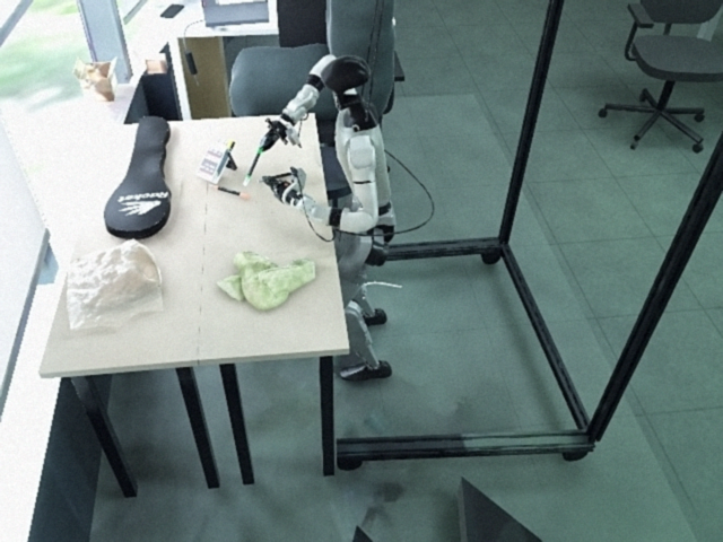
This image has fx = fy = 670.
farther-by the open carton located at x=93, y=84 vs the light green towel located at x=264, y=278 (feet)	4.1
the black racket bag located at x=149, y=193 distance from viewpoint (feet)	7.1
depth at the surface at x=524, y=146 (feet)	8.9
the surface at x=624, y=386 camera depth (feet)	7.0
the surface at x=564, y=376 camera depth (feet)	8.4
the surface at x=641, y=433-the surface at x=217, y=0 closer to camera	surface at x=641, y=433
